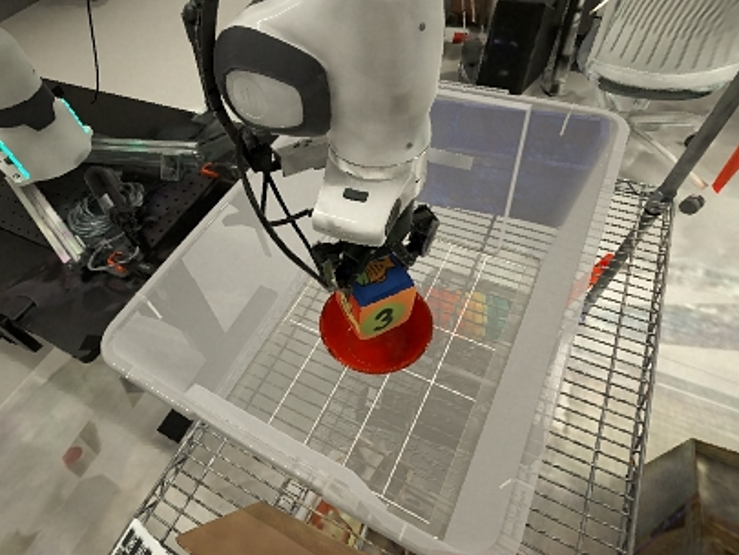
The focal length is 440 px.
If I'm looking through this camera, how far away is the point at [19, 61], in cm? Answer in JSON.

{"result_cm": 65.2}

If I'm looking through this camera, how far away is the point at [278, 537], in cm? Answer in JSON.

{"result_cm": 43.5}

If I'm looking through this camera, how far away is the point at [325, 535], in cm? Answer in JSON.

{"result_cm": 50.5}

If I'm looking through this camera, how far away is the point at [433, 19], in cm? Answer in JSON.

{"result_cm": 29.1}

